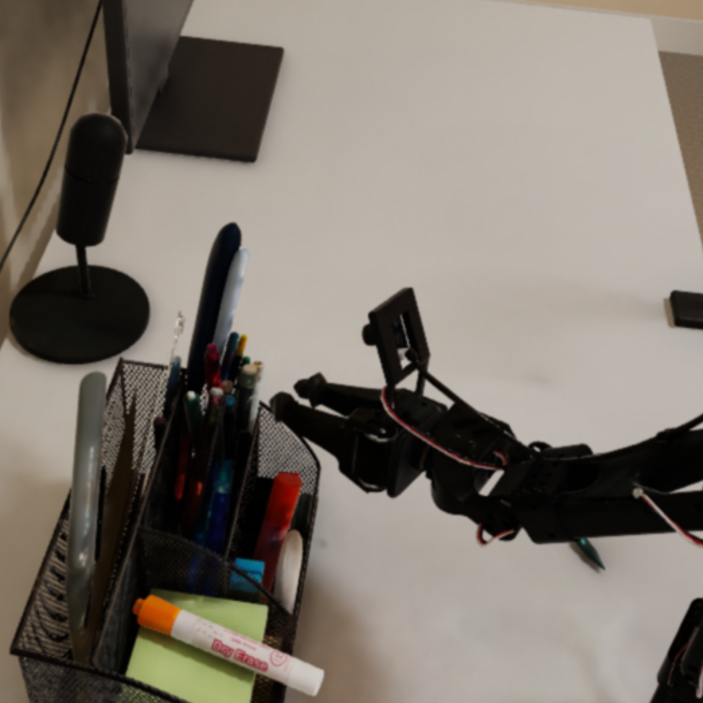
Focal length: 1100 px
Q: Distance of the tan ended pen @ [245, 382] relative to the black mesh organizer @ [114, 651]? Reply in plain English.
A: Just about 0.184 m.
Q: Say whether the black mesh organizer @ [114, 651] sits closer to the lens than the spot at [636, 71] does. (Y/N)
A: Y
Q: For this image, determine the depth of the tan ended pen @ [245, 382]. Reply in plain English.
A: 0.714 m or so.
Q: What distance is the spot at [652, 237] from the camera at? Reply in plain English.
A: 1.070 m, roughly.
Q: Verify: the spot at [241, 45] has smaller depth from the camera than the spot at [640, 594]. (Y/N)
A: N
Q: In this image, which is closer: the spot at [26, 530] or the spot at [176, 246]? Reply in plain English.
A: The spot at [26, 530] is in front.
